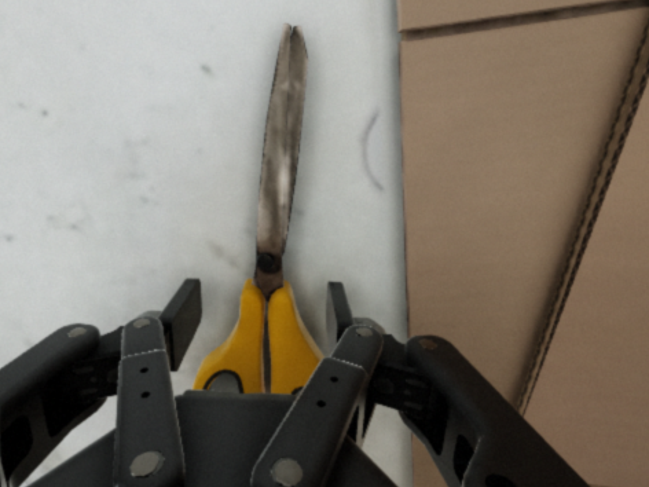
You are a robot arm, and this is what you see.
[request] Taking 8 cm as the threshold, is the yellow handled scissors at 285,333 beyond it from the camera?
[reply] Yes
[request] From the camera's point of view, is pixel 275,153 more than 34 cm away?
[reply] No
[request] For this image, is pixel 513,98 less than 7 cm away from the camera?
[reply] No
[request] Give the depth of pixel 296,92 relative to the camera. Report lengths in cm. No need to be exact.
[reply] 13 cm
